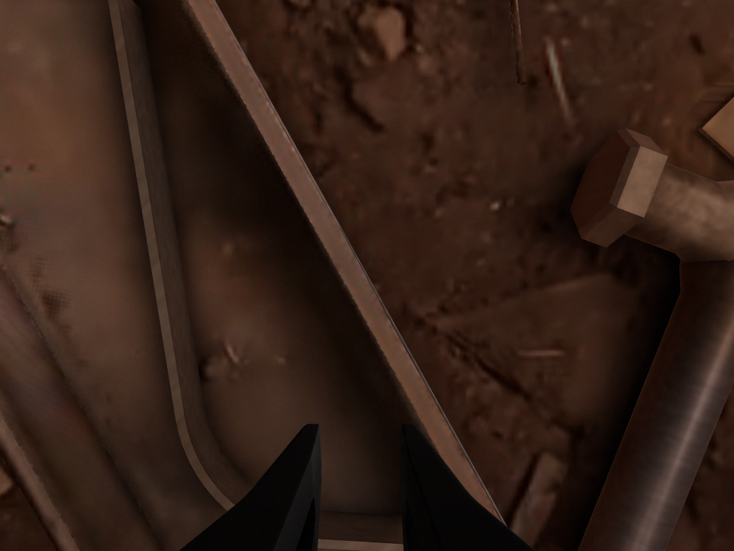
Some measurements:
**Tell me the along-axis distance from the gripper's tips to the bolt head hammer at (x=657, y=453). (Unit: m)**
0.04 m

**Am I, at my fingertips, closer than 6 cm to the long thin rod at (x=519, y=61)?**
no

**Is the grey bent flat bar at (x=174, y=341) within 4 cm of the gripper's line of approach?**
no

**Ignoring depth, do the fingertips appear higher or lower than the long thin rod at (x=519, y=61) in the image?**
lower

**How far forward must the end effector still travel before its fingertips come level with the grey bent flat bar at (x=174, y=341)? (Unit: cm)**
6 cm

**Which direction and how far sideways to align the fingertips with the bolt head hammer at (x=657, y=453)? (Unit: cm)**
right by 10 cm

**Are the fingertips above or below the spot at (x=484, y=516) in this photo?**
above

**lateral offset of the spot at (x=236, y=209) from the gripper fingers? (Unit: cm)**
left by 4 cm

